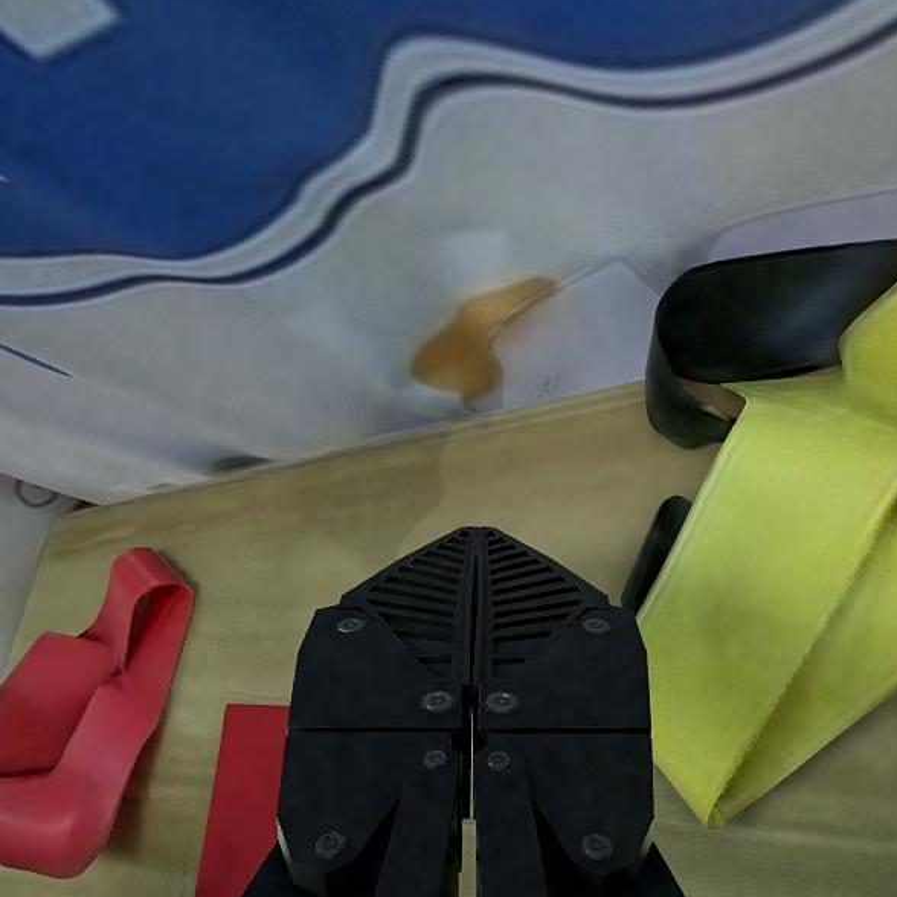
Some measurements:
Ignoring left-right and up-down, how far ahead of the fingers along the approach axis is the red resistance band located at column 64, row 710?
18.8cm.
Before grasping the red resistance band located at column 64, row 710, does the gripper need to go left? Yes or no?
Yes.
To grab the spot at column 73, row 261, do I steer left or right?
Left.
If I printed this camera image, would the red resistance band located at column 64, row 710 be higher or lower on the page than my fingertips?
Lower.
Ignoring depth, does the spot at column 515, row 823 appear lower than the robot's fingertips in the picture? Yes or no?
Yes.
